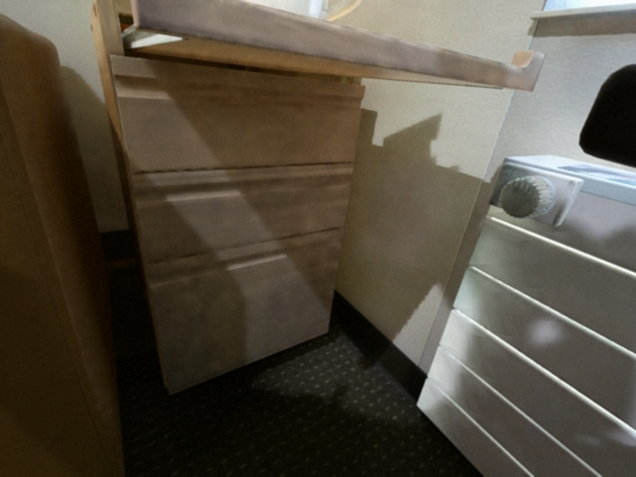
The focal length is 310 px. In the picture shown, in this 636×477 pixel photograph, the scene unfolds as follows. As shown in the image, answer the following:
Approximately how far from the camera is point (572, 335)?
0.334 metres

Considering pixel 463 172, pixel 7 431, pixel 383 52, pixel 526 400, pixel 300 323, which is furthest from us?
pixel 300 323

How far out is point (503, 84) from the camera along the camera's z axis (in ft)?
1.016

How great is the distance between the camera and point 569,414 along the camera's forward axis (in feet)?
1.146

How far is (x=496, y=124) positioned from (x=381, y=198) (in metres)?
0.281

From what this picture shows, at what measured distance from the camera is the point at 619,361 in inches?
11.96

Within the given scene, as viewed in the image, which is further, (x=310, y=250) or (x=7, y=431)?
(x=310, y=250)

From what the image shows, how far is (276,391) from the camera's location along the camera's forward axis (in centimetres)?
73.9

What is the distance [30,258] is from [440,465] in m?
0.749

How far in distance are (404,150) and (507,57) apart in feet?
0.738

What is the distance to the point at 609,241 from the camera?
29.6cm

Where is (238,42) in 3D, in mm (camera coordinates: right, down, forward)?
(-43, -106, 169)

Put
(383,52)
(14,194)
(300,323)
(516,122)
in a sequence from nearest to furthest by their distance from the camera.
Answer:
(383,52) → (14,194) → (516,122) → (300,323)

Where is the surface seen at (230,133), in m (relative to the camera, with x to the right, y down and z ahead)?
(-0.130, -0.157, 0.465)

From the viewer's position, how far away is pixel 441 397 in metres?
0.501

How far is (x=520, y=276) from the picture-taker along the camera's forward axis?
0.369 metres

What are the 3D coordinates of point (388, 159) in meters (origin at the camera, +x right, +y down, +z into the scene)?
(0.153, -0.173, 0.678)

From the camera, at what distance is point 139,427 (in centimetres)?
63.9

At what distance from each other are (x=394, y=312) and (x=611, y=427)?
0.439 m

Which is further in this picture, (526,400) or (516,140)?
(516,140)

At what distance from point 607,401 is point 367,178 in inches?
21.82

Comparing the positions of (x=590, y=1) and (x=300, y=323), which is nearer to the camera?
(x=590, y=1)

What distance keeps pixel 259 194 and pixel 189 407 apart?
0.506 m
